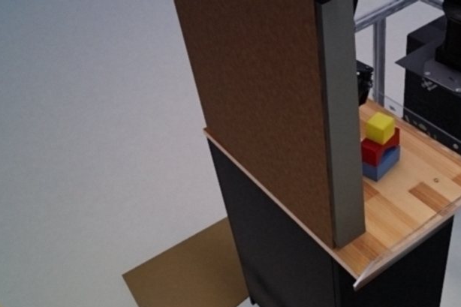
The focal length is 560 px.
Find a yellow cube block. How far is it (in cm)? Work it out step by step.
Pixel: (379, 128)
Edge pixels: (365, 122), (394, 134)
Size in pixels = √((394 − 365)² + (134 − 122)²) = 31 px
True size ≈ 4.5 cm
Distance = focal length × true size / size in pixels = 560 × 4.5 / 31 = 81.3 cm
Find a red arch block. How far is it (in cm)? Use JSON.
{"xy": [371, 155], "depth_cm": 77.1}
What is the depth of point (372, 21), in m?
1.17
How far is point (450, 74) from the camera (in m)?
0.93
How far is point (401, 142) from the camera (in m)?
0.85
